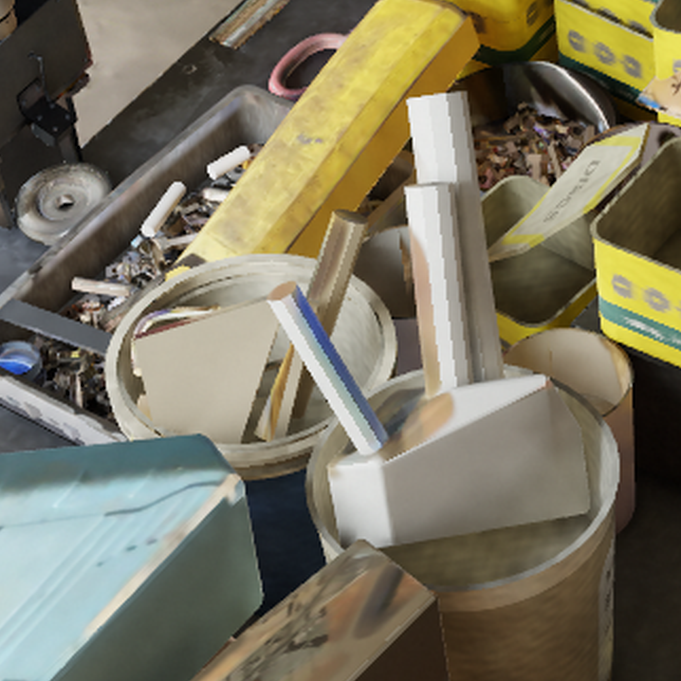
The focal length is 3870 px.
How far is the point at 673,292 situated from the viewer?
2.72 metres

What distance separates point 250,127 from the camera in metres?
3.17

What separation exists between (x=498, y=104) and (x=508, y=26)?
0.07 metres

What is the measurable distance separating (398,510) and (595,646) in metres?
0.19

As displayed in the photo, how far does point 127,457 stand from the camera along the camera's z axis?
256.3 cm

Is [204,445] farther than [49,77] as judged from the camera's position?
No

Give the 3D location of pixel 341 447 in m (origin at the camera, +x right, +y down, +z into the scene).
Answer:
(0.001, 0.074, 2.670)

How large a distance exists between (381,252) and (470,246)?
311mm

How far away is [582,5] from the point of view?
10.285ft

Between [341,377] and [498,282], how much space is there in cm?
50.5

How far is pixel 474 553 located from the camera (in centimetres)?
269.7

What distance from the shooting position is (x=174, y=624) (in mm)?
2504

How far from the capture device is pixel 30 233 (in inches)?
122.81

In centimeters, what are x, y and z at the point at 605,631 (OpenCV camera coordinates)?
(18.3, 20.1, 267.0)

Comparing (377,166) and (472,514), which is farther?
(377,166)

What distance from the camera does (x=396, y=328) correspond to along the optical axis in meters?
2.80
